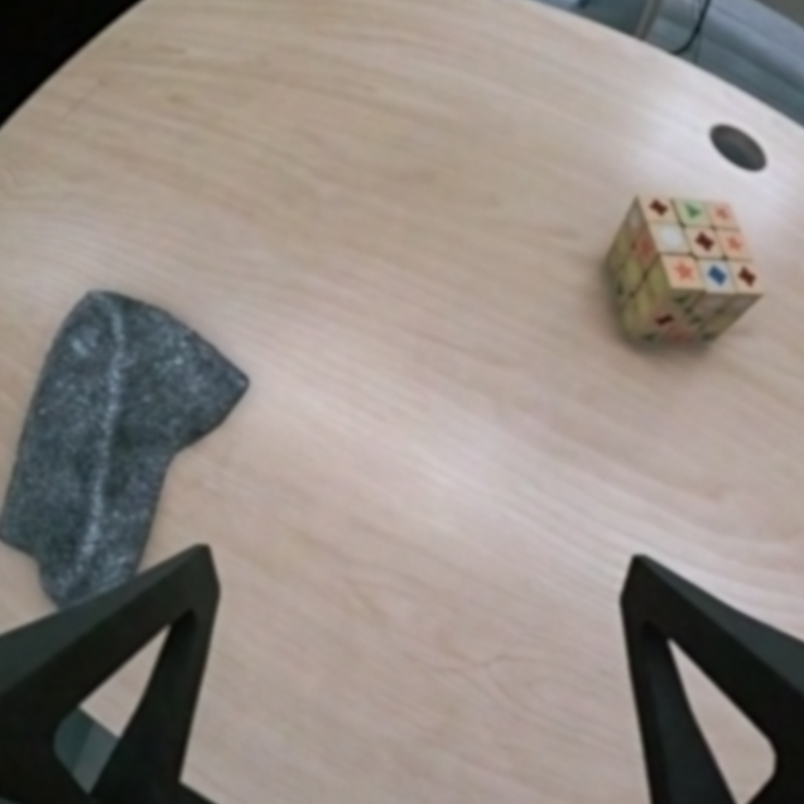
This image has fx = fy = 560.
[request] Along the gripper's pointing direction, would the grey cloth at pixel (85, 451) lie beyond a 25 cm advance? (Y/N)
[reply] N.
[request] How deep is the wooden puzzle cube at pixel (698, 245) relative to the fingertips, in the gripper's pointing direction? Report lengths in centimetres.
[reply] 16.7
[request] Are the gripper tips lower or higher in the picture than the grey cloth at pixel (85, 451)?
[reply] Lower.
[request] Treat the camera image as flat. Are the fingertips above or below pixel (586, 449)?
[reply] Below.
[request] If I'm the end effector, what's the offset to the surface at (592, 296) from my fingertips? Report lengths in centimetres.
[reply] 9.0 to the right; 1.2 up; 20.7 forward
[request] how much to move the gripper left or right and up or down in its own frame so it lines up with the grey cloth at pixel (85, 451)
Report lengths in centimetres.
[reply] 16.2 to the left; 3.6 down
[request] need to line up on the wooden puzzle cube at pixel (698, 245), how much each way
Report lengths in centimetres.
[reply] 12.9 to the right; 5.1 up
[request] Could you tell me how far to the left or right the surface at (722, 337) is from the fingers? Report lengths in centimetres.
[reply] 16.8 to the right
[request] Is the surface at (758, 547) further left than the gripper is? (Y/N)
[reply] N.
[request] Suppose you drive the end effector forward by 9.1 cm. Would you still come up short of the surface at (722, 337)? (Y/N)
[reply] Y.
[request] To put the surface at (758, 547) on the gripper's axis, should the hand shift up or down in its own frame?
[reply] down
